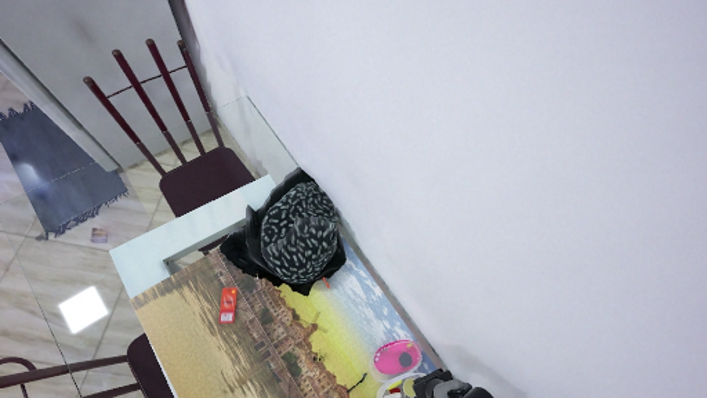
How far is the red needle pack at column 228, row 318 located from the black garment at column 250, row 241? A rough figure will do. Reply in plain English.
As the crow flies, the red needle pack at column 228, row 318 to the black garment at column 250, row 241 is 22cm.
is the dark red chair at column 8, row 382 behind the red needle pack at column 228, row 318 depth-wise
Return a boolean.
False
Need depth of the black garment at column 250, row 241 from the camera. A rough figure will do. Reply in plain English.
From the viewpoint of this photo, the black garment at column 250, row 241 is 96cm away.
Depth reading at point column 296, row 274? A rough figure will do. Reply in plain English.
The depth at point column 296, row 274 is 91cm.
How far does point column 605, row 91 lie from the point of view of this shot? A rough figure will do. Reply in plain English.
The distance between the lens and point column 605, row 91 is 30cm.
Quick check: how far is the dark red chair at column 8, row 382 from point column 127, row 49? A rough figure will do. Reply in plain English.
In the real scene, the dark red chair at column 8, row 382 and point column 127, row 49 are separated by 113cm, point to point.
How far is point column 111, row 76 from me, looking through this camera? A rough figure will do. Reply in plain English.
Looking through the camera, point column 111, row 76 is about 137cm away.
Guess how far point column 593, row 347 is from the lens. A rough figure will do. Reply in plain English.
The distance from the camera to point column 593, row 347 comes out to 48cm.
